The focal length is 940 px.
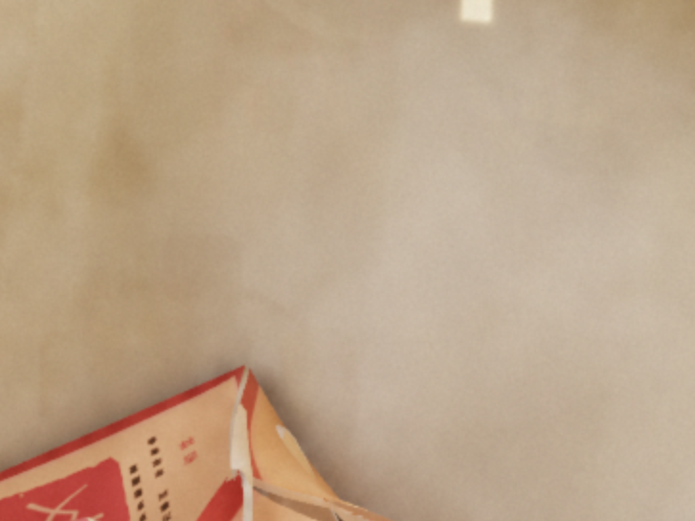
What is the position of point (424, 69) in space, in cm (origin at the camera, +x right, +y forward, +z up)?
(2.1, 26.0, 5.3)

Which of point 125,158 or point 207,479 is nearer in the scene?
point 207,479

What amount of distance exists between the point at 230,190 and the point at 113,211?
31 mm

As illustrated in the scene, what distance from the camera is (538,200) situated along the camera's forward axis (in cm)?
26.4

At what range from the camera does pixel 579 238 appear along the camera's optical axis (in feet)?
0.874

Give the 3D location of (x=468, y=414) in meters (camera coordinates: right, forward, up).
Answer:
(0.033, 0.260, -0.042)

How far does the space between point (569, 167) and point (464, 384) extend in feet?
0.224

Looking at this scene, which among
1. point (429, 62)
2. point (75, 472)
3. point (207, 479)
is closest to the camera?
point (207, 479)

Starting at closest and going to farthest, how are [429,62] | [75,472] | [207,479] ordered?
[207,479], [75,472], [429,62]

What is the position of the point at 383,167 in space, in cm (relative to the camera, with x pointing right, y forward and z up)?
(1.0, 25.7, 2.5)

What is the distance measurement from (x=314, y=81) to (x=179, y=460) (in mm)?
105

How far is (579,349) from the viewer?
10.46 inches

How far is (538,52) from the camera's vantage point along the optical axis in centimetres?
26.5

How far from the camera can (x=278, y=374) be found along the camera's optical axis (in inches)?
9.89

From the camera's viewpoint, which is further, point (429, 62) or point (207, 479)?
point (429, 62)

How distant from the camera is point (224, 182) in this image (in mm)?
250

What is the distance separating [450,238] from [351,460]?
2.60 inches

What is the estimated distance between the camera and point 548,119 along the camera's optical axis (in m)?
0.265

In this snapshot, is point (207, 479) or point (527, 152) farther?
point (527, 152)

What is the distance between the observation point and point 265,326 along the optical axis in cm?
25.1

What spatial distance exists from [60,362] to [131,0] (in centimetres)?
9.5

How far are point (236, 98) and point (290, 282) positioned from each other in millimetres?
51

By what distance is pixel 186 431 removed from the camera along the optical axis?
23.1 cm
